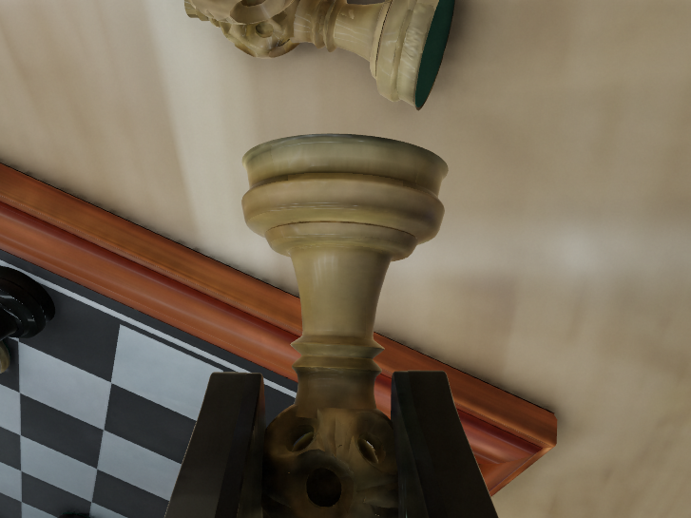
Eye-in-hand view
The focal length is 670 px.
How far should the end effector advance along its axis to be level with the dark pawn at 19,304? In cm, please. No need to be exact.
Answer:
13
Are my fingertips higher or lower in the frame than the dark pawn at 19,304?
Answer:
lower
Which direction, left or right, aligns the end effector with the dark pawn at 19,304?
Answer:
left
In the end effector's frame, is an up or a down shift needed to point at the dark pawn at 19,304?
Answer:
down
